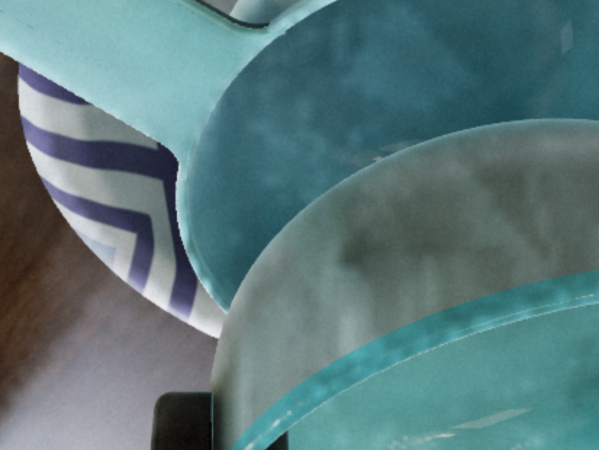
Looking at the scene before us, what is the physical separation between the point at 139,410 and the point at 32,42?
185mm

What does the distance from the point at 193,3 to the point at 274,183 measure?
7.2 centimetres

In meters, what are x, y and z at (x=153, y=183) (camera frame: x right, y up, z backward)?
(-0.031, 0.009, -0.188)

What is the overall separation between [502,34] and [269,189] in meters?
0.058

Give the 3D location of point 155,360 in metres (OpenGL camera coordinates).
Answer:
(-0.044, -0.042, -0.271)

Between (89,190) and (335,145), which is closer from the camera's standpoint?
(89,190)

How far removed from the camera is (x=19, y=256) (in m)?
0.238

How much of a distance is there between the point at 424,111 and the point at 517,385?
0.072m

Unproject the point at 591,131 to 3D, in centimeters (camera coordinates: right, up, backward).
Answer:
(3.1, 1.0, -9.8)

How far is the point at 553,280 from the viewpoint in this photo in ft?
0.261

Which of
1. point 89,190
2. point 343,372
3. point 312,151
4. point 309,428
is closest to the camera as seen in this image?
point 343,372

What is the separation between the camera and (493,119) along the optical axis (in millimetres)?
199

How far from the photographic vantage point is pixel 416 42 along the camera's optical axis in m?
0.188

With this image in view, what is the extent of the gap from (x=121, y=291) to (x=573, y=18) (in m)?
0.138

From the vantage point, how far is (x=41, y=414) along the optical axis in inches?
11.47

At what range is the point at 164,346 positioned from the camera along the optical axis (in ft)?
0.873

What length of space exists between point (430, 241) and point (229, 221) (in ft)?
0.293

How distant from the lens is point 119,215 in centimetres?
17.9

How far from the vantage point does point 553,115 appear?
0.632ft

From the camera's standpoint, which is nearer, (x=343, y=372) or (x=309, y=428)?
(x=343, y=372)

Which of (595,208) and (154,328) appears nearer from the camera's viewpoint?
(595,208)

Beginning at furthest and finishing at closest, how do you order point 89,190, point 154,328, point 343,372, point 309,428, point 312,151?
point 154,328 → point 312,151 → point 89,190 → point 309,428 → point 343,372

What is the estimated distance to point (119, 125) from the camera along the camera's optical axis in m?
0.176
